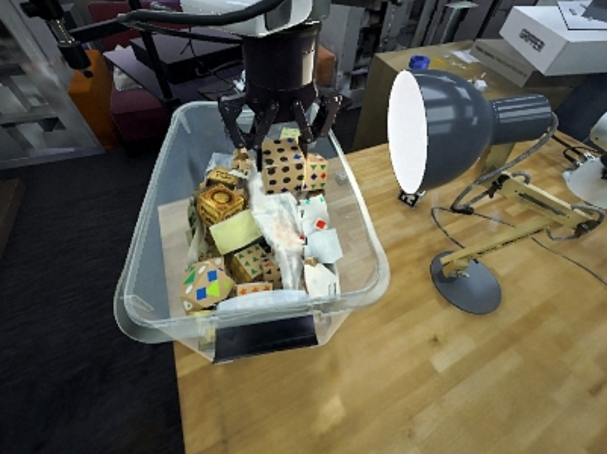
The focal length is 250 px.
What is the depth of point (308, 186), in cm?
48.2
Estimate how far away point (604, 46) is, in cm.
113.1
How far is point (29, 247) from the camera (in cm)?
140.2
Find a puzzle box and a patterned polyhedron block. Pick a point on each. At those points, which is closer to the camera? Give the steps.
Puzzle box: at (218, 205), depth ≈ 44.7 cm
Patterned polyhedron block: at (209, 291), depth ≈ 37.5 cm
Comparison: 37.5 < 44.7
Answer: patterned polyhedron block
